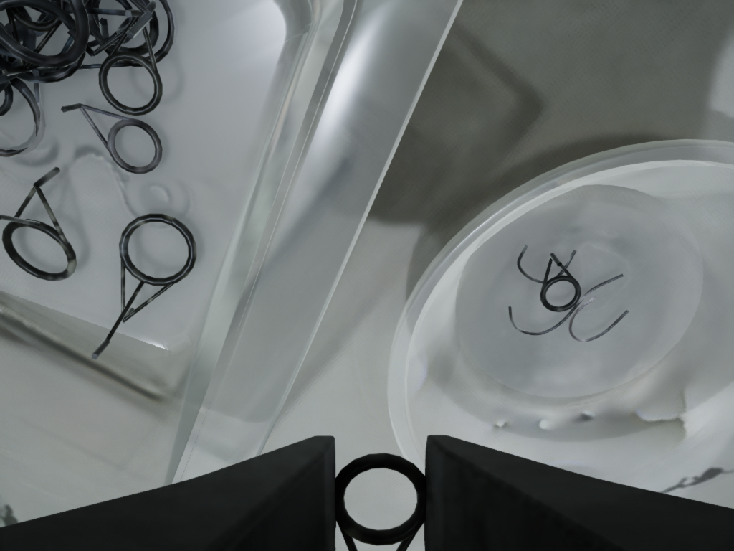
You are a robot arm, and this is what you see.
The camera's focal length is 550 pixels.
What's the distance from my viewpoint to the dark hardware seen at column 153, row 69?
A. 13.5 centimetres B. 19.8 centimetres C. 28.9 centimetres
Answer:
A. 13.5 centimetres
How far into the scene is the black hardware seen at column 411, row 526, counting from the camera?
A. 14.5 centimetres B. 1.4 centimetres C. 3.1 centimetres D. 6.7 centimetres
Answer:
D. 6.7 centimetres
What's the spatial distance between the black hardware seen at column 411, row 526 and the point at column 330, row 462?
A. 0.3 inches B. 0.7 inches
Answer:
B. 0.7 inches
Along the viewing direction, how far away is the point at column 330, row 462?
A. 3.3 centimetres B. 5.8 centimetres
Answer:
B. 5.8 centimetres
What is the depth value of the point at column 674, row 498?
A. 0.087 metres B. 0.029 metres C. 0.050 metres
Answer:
B. 0.029 metres
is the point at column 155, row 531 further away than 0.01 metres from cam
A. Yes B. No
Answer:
A. Yes
